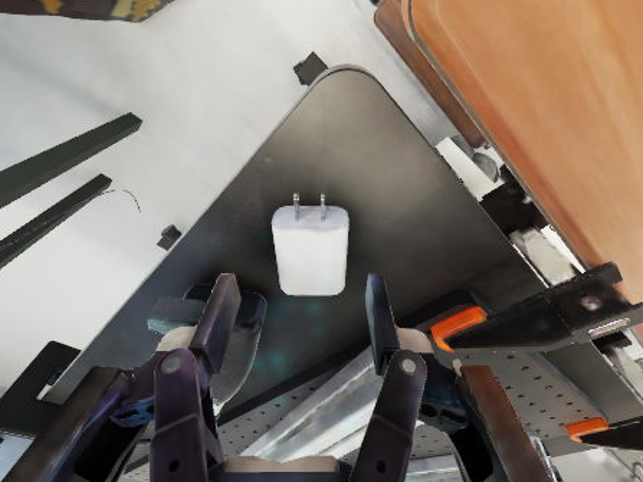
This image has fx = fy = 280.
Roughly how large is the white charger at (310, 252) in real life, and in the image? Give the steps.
True span ≈ 5.1 cm
Opposite edges: (310, 206), (310, 294)
Span in the image = 294 - 206 = 88 px
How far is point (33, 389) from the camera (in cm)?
29.9
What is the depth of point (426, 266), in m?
0.179
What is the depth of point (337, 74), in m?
0.114
